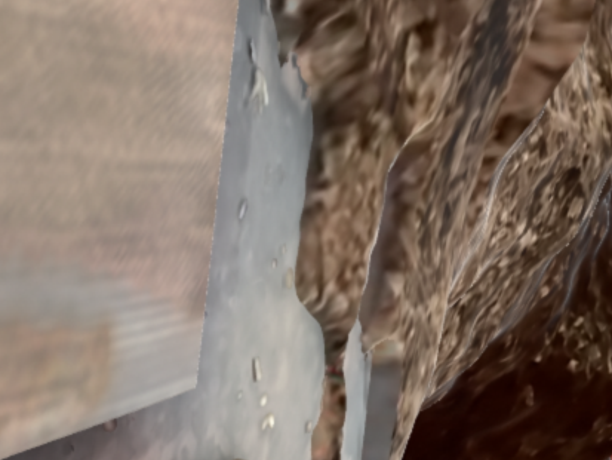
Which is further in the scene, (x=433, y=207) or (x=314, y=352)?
(x=433, y=207)

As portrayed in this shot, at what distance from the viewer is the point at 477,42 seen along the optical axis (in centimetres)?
32.8

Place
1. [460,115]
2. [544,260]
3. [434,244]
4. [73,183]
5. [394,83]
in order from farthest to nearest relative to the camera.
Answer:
[544,260], [434,244], [460,115], [394,83], [73,183]

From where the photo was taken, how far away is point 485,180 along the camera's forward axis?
39.6 centimetres

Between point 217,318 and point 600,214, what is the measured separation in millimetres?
379

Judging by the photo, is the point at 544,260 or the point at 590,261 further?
the point at 590,261

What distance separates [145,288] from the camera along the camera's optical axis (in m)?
0.200

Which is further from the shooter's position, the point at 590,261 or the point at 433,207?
the point at 590,261

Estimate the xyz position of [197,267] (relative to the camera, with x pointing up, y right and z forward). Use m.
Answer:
(-0.008, -0.022, 0.216)

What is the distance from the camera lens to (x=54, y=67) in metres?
0.167

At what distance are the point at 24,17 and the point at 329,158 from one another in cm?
14.0

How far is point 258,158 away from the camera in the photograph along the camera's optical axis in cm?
26.1

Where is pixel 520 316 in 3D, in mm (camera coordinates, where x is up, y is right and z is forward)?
(-46, 113, 568)

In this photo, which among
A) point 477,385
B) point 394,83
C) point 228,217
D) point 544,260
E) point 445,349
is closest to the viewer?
point 228,217

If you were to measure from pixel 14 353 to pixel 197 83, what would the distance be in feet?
0.213

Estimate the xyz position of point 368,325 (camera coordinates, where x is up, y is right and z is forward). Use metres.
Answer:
(-0.031, 0.020, 0.344)

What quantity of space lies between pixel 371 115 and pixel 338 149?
13 mm

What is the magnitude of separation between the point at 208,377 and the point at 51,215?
9.4 centimetres

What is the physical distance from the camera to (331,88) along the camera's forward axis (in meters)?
0.283

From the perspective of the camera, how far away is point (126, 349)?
0.649 feet

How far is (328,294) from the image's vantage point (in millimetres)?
305

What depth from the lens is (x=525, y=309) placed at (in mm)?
563

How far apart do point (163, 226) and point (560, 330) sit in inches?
17.68
